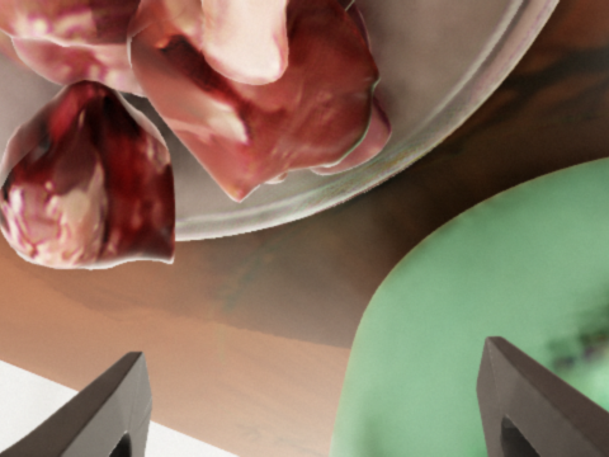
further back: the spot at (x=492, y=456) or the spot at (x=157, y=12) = the spot at (x=157, y=12)
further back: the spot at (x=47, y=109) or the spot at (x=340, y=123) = the spot at (x=47, y=109)
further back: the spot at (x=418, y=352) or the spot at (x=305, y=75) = the spot at (x=418, y=352)
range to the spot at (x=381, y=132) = 212 mm
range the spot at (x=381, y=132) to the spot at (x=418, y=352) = 76 mm
